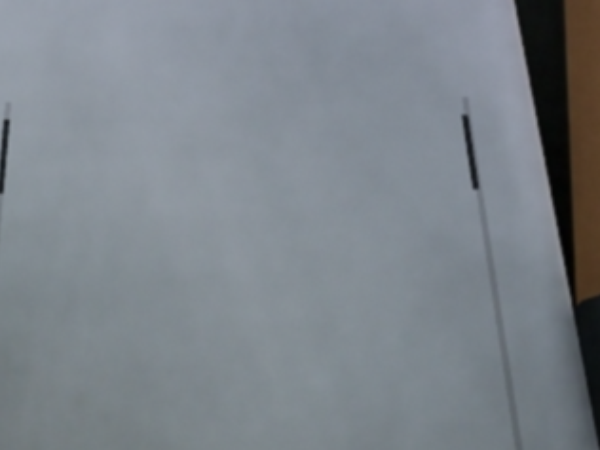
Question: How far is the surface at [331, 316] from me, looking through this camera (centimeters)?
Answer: 7.1 centimeters

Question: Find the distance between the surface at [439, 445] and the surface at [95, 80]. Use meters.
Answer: 0.047 meters

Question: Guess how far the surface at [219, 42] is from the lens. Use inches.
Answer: 3.1 inches

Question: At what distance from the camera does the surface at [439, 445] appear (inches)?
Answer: 2.7 inches

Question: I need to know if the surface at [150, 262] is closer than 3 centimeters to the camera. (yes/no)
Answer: no

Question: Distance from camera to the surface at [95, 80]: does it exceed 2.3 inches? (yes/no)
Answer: yes

